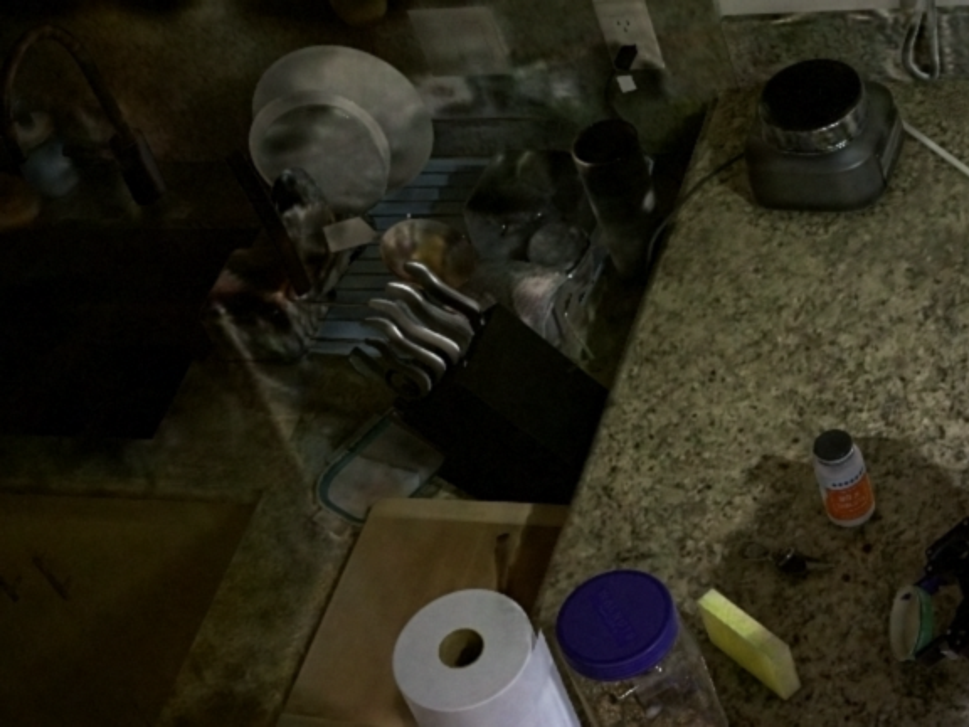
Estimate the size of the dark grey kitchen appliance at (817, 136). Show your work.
Physical span ≈ 18.9 cm
Edges: (746, 136), (904, 136)
Span in pixels = 904 − 746 = 158 px
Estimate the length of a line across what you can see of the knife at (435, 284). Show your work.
Physical span ≈ 11.5 cm
Edges: (405, 260), (484, 323)
Span in pixels = √((484 − 405)² + (323 − 260)²) = 101 px
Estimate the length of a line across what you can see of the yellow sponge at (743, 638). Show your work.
Physical span ≈ 13.1 cm
Edges: (696, 601), (800, 683)
Span in pixels = √((800 − 696)² + (683 − 601)²) = 132 px
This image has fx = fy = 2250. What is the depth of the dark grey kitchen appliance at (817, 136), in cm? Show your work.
Distance from the camera = focal length × physical span / span in pixels = 2250 × 18.9 / 158 = 269.1 cm
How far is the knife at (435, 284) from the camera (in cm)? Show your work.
Distance from the camera = focal length × physical span / span in pixels = 2250 × 11.5 / 101 = 256.2 cm
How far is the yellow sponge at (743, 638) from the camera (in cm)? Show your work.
Distance from the camera = focal length × physical span / span in pixels = 2250 × 13.1 / 132 = 223.3 cm
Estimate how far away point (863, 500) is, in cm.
231.3
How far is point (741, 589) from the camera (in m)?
2.31
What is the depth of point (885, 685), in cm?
218.6
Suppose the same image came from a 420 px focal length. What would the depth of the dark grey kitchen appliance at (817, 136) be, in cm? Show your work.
Distance from the camera = focal length × physical span / span in pixels = 420 × 18.9 / 158 = 50.2 cm
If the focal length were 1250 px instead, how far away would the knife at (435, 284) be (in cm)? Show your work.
Distance from the camera = focal length × physical span / span in pixels = 1250 × 11.5 / 101 = 142.3 cm
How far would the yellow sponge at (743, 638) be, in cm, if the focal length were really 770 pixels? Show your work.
Distance from the camera = focal length × physical span / span in pixels = 770 × 13.1 / 132 = 76.4 cm
